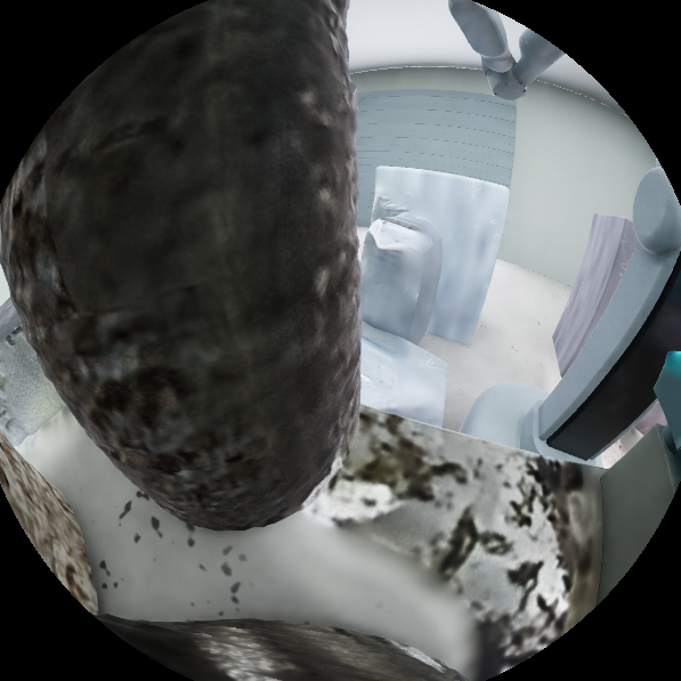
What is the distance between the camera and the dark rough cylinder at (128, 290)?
The depth is 4.3 cm.

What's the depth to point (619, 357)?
Approximately 24.9 cm.

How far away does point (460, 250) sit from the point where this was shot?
Depth: 109.0 cm.

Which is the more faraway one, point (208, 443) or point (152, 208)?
Farther: point (208, 443)

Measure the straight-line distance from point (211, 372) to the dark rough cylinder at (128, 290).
My estimate is 3.1 cm.

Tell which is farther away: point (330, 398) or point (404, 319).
Point (404, 319).

